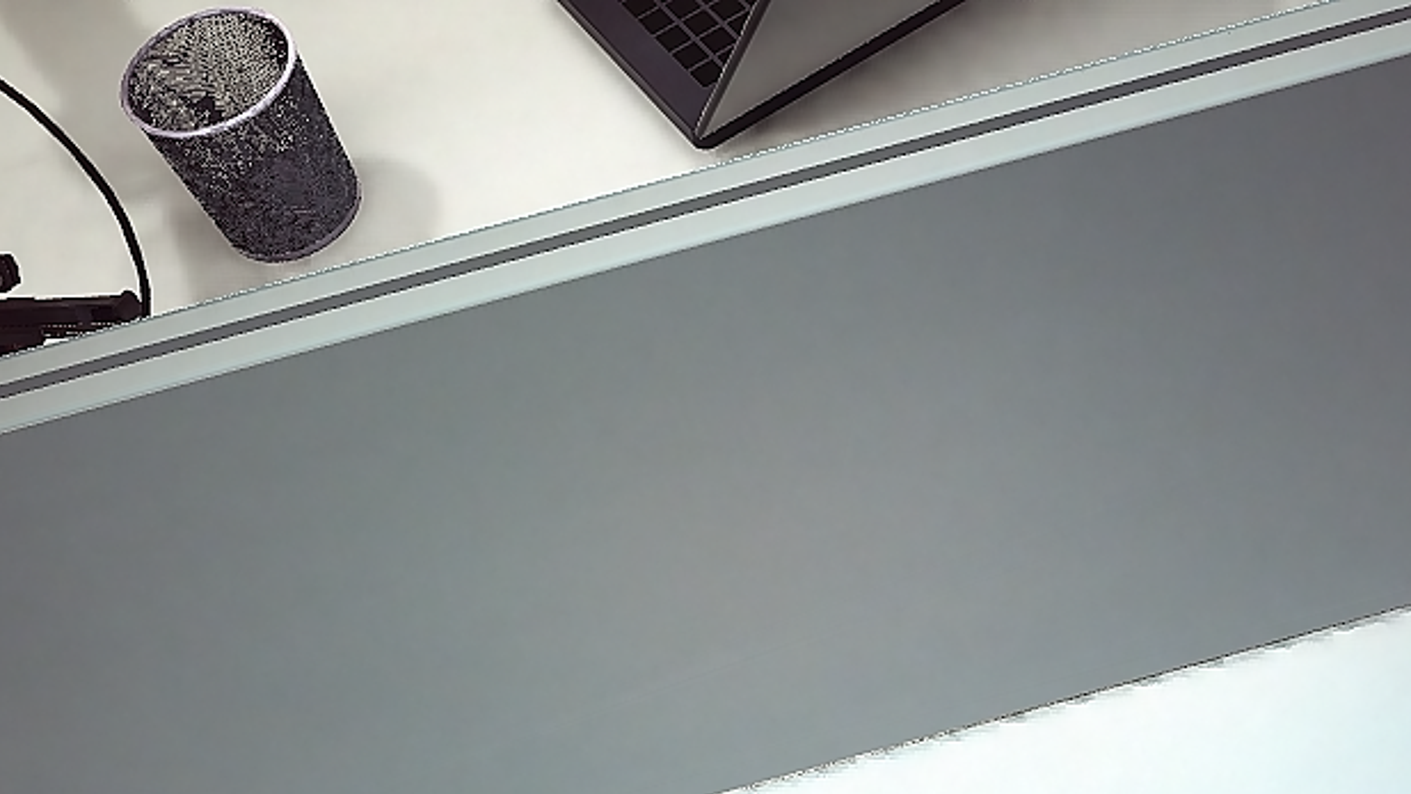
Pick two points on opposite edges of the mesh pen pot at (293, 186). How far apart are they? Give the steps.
Real span ≈ 8.3 cm
Edge pixels: (186, 185), (312, 82)
Span in pixels = √((312 - 186)² + (185 - 82)²) = 163 px
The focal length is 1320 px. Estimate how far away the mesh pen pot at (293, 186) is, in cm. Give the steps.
Depth = focal length · real span / span in pixels = 1320 · 8.3 / 163 = 67.2 cm
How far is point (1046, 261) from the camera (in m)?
0.279
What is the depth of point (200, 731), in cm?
36.9
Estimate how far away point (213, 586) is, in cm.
30.9
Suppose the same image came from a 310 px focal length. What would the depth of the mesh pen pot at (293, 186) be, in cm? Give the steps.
Depth = focal length · real span / span in pixels = 310 · 8.3 / 163 = 15.8 cm
